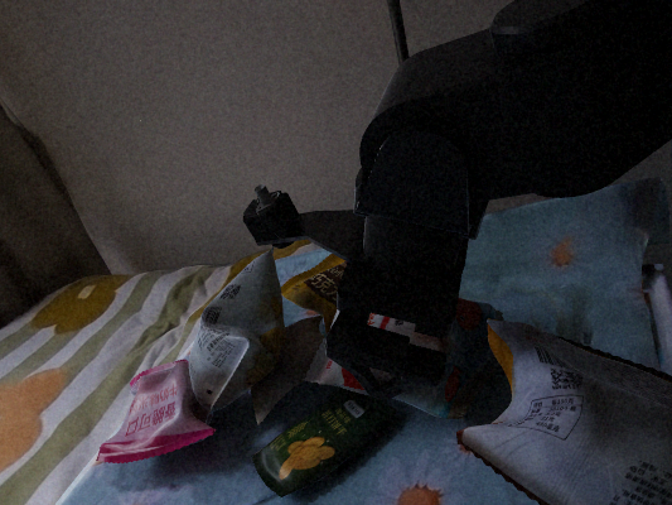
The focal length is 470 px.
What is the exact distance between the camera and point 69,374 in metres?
0.910

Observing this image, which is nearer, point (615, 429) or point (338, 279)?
point (615, 429)

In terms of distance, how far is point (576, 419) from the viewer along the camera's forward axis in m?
0.207

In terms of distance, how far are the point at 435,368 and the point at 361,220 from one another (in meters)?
0.100

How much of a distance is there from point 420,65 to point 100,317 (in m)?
1.072

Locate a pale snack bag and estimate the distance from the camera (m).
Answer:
[232,356], 0.344 m

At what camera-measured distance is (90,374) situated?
2.940ft

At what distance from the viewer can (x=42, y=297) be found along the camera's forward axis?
1361 millimetres

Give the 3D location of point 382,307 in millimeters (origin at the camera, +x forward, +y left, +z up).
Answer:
(253, -25, -30)

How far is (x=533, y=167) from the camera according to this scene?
0.646 feet

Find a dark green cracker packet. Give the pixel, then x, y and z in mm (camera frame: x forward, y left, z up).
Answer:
(289, 453), at (330, 33, -142)

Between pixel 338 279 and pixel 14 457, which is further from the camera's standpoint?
pixel 14 457

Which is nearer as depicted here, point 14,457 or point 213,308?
point 213,308

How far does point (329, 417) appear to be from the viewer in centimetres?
34.9

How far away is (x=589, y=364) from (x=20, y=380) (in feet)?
3.475

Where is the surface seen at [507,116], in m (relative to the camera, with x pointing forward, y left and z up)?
(0.185, -0.067, 0.053)

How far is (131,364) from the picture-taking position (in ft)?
2.903

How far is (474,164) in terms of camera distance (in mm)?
204

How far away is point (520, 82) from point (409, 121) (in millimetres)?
45
